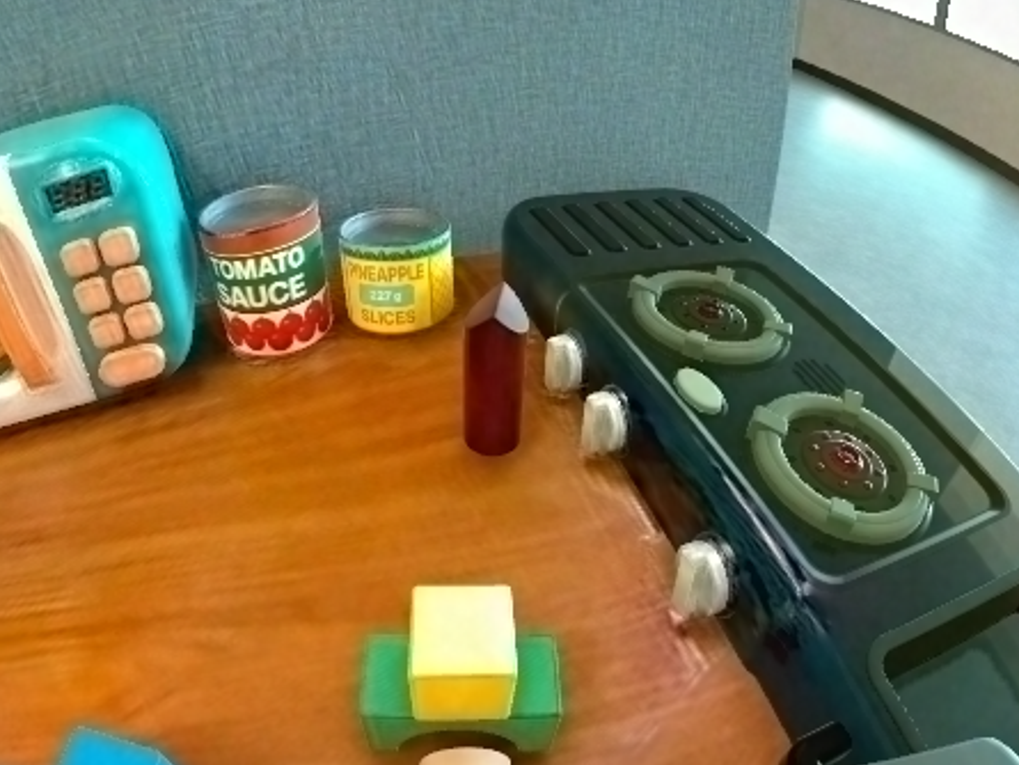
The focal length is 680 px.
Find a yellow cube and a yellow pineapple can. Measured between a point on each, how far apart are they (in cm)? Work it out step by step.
Yellow cube: pixel (459, 624), depth ~ 18.7 cm
Yellow pineapple can: pixel (395, 246), depth ~ 34.9 cm
Offset across the image ~ 16.8 cm
Depth offset = 34.9 - 18.7 = 16.2 cm
Distance = sqrt(offset across the image**2 + depth offset**2) = sqrt(16.8**2 + 16.2**2) = 23.3 cm
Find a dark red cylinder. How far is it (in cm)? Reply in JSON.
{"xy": [484, 342], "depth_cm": 27.2}
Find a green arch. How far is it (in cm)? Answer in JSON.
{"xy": [536, 685], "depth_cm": 20.3}
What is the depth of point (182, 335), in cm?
34.1
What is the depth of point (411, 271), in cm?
36.2
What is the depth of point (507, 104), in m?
0.389
